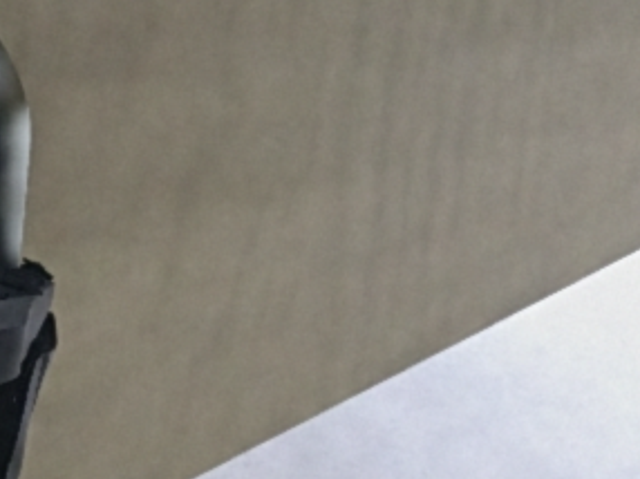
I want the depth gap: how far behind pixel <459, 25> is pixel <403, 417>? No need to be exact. Roughly 56 cm
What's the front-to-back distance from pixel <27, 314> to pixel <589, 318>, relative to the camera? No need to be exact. Roughly 77 cm
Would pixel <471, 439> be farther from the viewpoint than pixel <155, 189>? Yes
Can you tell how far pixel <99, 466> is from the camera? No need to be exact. Roughly 73 cm
